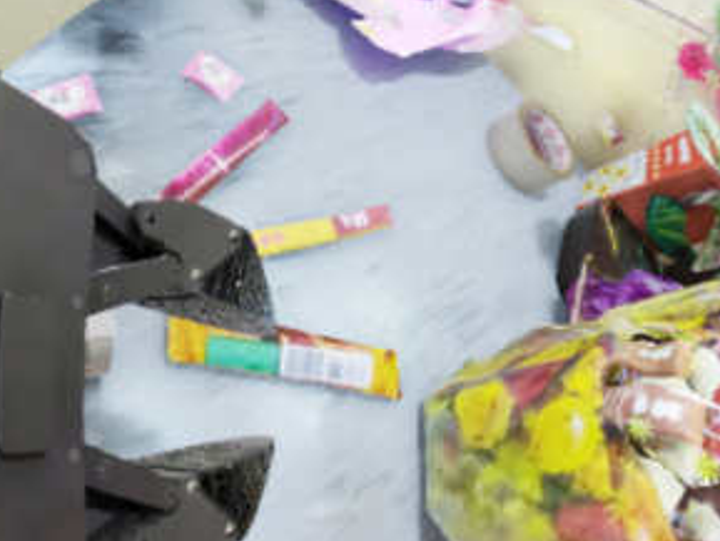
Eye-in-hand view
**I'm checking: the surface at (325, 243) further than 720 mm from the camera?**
Nope

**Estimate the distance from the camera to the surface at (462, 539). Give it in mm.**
301 mm

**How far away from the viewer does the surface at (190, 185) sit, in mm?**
318 mm

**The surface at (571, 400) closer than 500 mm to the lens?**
Yep

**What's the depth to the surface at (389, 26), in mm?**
434 mm

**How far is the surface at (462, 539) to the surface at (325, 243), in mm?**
218 mm

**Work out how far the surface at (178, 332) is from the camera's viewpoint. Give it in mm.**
288 mm

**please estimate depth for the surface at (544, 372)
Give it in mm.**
290 mm

